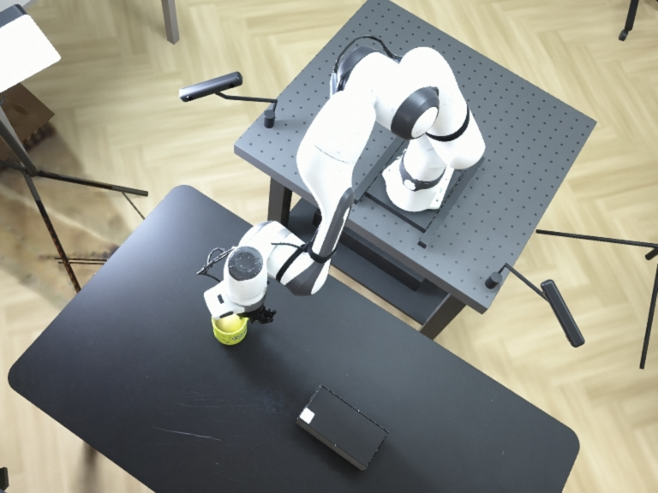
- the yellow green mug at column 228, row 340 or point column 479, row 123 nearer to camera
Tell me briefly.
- It's the yellow green mug at column 228, row 340.
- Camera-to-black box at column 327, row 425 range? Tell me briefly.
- I'd say 1.50 m.
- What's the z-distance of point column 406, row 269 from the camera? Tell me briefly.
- Maybe 2.33 m.
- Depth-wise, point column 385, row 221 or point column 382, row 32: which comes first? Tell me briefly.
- Point column 385, row 221 sits closer.
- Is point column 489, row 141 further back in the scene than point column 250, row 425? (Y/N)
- Y.
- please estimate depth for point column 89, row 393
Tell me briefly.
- It's 1.54 m away.
